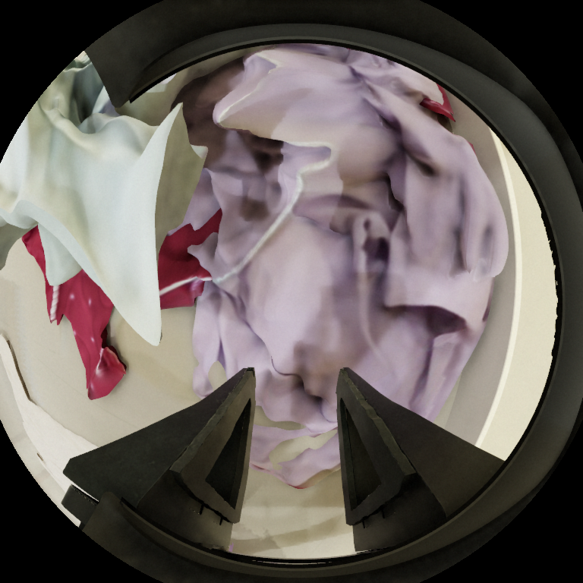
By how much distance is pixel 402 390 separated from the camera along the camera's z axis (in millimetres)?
178

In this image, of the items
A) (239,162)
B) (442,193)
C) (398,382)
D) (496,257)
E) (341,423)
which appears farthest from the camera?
(398,382)

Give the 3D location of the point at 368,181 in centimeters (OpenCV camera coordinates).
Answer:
(6.4, -9.2, 15.9)

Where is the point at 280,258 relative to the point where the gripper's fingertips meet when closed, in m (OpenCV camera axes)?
(-0.010, -0.062, 0.058)

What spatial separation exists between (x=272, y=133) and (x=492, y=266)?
17.4 centimetres

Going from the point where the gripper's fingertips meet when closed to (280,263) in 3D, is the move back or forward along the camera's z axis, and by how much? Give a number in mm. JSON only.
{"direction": "forward", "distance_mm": 58}

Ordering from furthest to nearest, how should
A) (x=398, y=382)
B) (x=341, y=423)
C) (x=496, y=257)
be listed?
(x=398, y=382) > (x=496, y=257) > (x=341, y=423)

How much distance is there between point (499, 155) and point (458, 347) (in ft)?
0.660

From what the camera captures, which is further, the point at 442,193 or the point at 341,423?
the point at 442,193

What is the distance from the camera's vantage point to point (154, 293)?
0.080 metres

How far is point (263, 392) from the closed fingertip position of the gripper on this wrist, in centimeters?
11.3

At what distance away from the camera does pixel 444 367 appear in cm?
17.7

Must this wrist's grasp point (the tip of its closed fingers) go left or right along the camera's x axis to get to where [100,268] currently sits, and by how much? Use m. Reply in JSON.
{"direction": "left", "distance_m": 0.089}

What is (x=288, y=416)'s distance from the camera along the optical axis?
0.598 ft

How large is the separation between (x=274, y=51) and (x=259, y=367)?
270 mm

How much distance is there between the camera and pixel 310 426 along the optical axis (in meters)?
0.178

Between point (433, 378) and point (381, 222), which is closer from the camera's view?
point (381, 222)

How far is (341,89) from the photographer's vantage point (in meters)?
0.128

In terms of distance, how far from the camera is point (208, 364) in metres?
0.194

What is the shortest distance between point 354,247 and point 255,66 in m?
0.164

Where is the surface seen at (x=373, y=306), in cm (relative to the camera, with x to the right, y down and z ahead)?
(6.3, 1.1, 16.1)

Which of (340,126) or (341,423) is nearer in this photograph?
(341,423)

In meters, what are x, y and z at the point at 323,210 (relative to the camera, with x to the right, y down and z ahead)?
(0.024, -0.060, 0.155)

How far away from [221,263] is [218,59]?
18.0 cm

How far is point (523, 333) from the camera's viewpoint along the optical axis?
116 millimetres

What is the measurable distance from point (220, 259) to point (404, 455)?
0.166 meters

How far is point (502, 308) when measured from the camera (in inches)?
5.51
